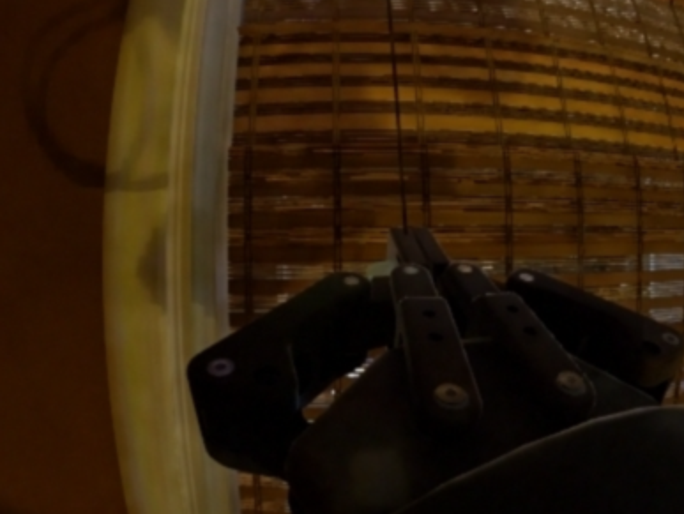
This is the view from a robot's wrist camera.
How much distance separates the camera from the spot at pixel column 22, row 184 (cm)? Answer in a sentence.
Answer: The distance between the lens and the spot at pixel column 22, row 184 is 22.0cm.
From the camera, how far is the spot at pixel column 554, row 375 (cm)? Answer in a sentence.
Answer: The range from the camera to the spot at pixel column 554, row 375 is 7.7cm.
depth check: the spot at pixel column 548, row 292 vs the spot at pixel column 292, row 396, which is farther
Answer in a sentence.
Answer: When the spot at pixel column 548, row 292 and the spot at pixel column 292, row 396 are compared by camera distance, the farther is the spot at pixel column 548, row 292.
